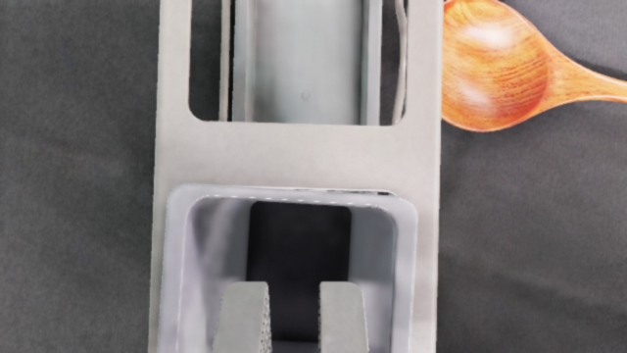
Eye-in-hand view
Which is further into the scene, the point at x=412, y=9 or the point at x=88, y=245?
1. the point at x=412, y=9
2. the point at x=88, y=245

2

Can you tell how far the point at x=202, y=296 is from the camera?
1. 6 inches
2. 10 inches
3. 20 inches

1

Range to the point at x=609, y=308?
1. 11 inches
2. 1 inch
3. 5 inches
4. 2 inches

1

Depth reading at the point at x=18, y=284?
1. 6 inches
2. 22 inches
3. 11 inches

3

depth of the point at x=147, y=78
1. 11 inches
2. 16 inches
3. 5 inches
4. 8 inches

1

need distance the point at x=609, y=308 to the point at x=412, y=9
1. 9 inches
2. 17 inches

1

